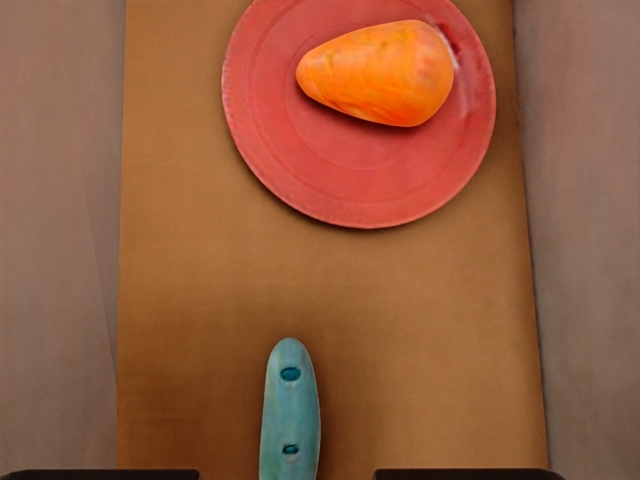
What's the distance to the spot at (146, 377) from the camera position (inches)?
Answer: I'd say 6.6 inches.
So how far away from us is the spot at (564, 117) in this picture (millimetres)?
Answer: 159 millimetres.
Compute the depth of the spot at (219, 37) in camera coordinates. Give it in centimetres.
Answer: 18.1 centimetres.
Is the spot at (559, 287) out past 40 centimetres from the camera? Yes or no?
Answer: no
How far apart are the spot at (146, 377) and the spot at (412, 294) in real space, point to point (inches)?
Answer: 3.7 inches or so.
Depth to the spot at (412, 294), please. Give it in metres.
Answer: 0.176 metres or so.
